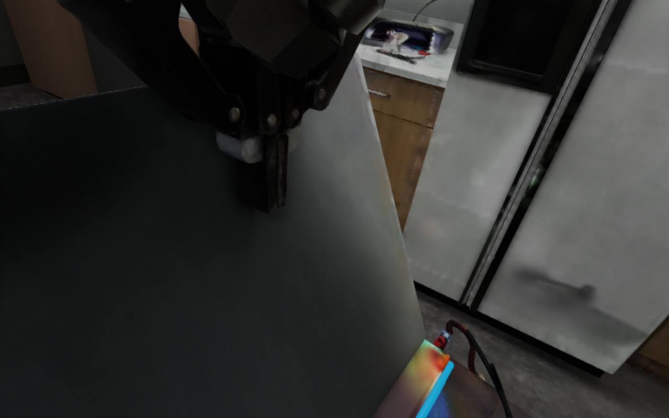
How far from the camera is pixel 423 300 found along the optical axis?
1642 mm

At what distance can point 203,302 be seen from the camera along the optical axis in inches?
6.59

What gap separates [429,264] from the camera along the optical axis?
1.52 metres

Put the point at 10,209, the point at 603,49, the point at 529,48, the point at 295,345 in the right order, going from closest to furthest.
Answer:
the point at 10,209 → the point at 295,345 → the point at 603,49 → the point at 529,48

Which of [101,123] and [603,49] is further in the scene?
[603,49]

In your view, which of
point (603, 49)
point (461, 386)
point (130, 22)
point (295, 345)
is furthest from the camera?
point (603, 49)

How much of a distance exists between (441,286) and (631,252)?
0.64m

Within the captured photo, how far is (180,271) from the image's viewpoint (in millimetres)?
160

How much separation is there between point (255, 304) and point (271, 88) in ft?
0.35

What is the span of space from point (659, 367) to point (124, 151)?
1.92 metres

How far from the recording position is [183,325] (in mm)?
161

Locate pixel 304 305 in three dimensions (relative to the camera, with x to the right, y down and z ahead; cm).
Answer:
(-1.7, 5.5, 21.5)

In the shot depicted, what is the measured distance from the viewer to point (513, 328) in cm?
150.5

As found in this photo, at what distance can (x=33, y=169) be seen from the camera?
12.3 centimetres

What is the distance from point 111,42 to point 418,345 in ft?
0.97

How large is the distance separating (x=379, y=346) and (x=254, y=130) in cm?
18.9

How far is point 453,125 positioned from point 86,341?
48.52 inches

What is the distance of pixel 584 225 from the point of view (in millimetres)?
1151

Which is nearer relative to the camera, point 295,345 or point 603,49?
point 295,345

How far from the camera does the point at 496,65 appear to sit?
1074 mm

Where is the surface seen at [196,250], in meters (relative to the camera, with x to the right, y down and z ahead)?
(-0.061, 0.018, 0.165)

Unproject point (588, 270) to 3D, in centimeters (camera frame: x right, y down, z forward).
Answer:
(81.1, 19.6, 120.2)

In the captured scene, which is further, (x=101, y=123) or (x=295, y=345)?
(x=295, y=345)
